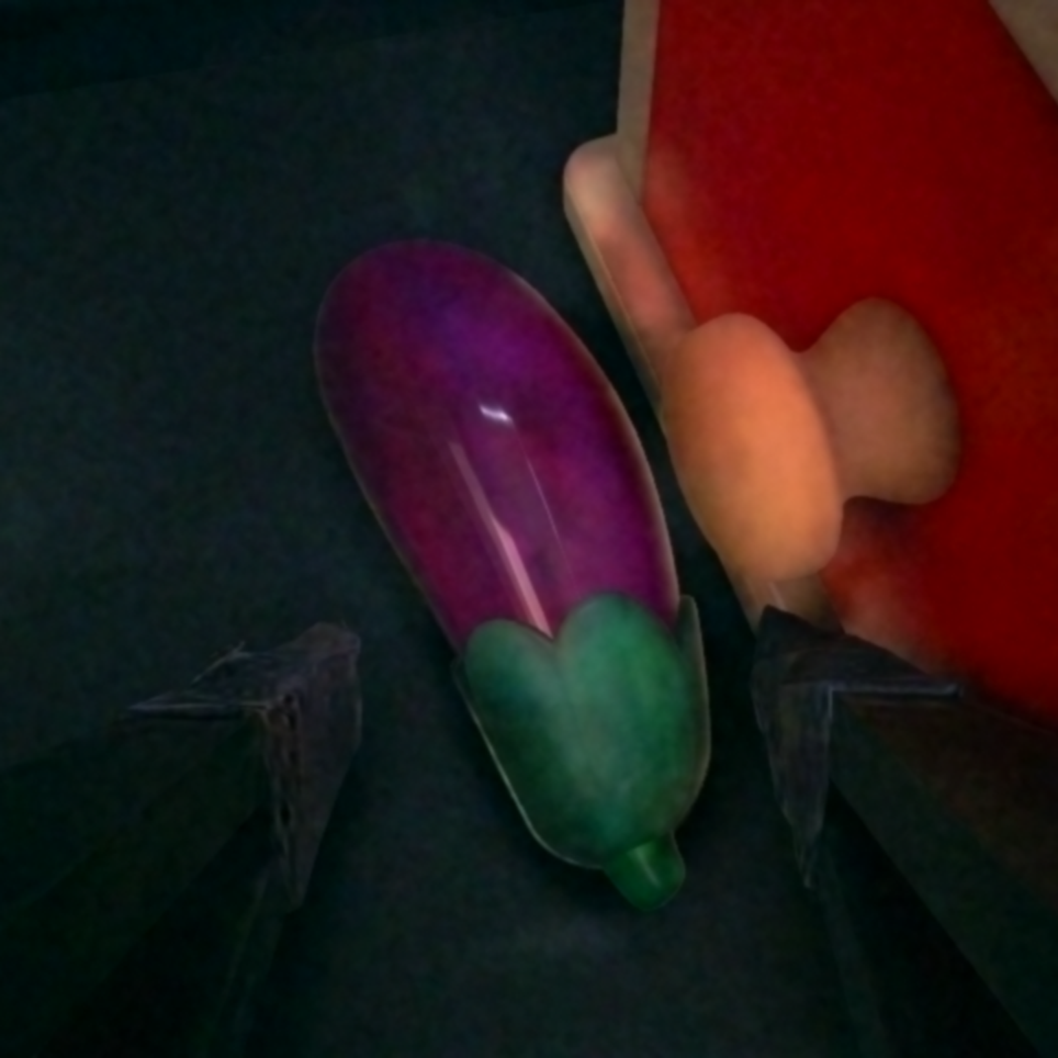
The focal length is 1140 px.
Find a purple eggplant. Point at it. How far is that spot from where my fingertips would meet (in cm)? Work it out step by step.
Where the fingertips would meet: at (557, 635), depth ~ 13.4 cm
Purple eggplant: at (539, 537), depth ~ 12.6 cm
Ahead = object depth - fingertip depth = 12.6 - 13.4 = -0.8 cm
Right of the fingertips ~ -0.2 cm
Down from the fingertips ~ -1.2 cm
Straight-line distance = sqrt(ahead**2 + right**2 + down**2) = sqrt((-0.8)**2 + (-0.2)**2 + (-1.2)**2) = 1.5 cm
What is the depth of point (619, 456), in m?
0.133
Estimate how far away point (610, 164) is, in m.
0.170
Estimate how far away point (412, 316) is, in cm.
13.2
